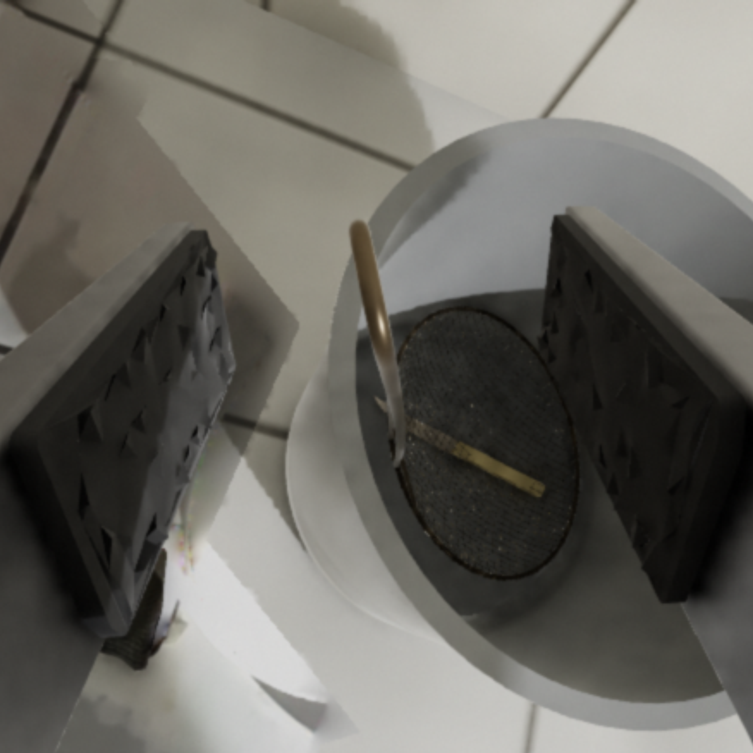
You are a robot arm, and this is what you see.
How far ahead of the fingertips is point 593,172, measured along the gripper's pointing direction? Measure in inches. Answer: roughly 12.0 inches
How far off is point 427,600 from the hand's fingertips? Measure in inches. Answer: roughly 7.8 inches
How far away from the viewer does point 638,654 sit? Measure in inches. Answer: roughly 15.2 inches
